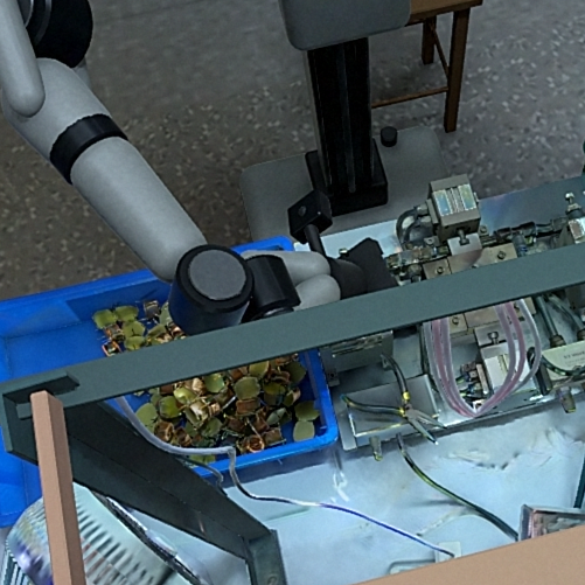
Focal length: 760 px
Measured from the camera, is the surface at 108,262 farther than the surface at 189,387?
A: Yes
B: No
A
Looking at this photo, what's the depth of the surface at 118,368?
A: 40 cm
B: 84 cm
A
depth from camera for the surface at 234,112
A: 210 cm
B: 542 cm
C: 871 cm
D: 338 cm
A
